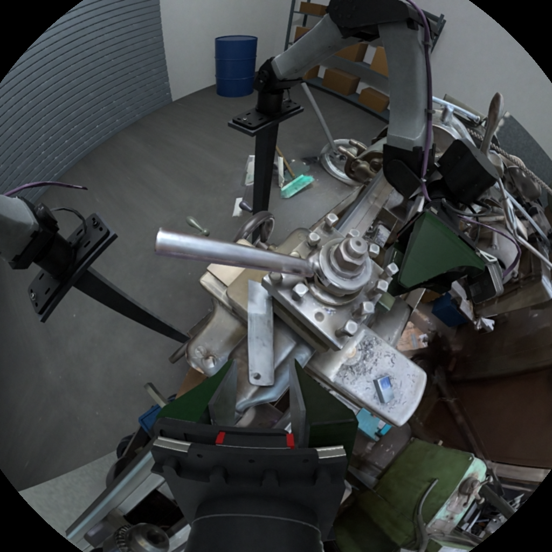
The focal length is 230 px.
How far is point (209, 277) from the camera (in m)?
0.28
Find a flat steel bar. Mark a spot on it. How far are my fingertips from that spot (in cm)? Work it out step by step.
Where the fingertips would meet: at (264, 374), depth ≈ 16.3 cm
Flat steel bar: at (260, 364), depth ≈ 18.4 cm
Ahead = object depth − fingertip depth = 18.4 − 16.3 = 2.1 cm
Right of the fingertips ≈ -0.4 cm
Down from the fingertips ≈ 0.0 cm
Straight-line distance = √(ahead² + right² + down²) = √(2.1² + (-0.4)² + 0.0²) = 2.1 cm
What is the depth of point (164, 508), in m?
0.23
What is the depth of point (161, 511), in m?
0.23
